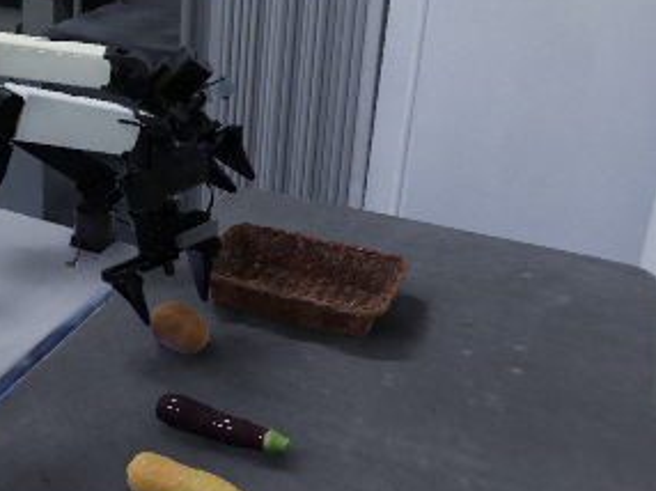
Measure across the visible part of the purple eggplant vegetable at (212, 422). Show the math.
Actual size ≈ 16.3 cm
Endpoints: (156, 404), (288, 448)
Size in pixels = √((288 − 156)² + (448 − 404)²) = 139 px
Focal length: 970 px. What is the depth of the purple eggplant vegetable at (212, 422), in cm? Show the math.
Distance from the camera = focal length × actual size ÷ size in pixels = 970 × 16.3 ÷ 139 = 113.7 cm
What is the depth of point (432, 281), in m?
1.54
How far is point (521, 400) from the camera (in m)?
1.25
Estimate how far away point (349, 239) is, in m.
1.67
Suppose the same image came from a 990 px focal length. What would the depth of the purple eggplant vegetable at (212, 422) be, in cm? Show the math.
Distance from the camera = focal length × actual size ÷ size in pixels = 990 × 16.3 ÷ 139 = 116.1 cm
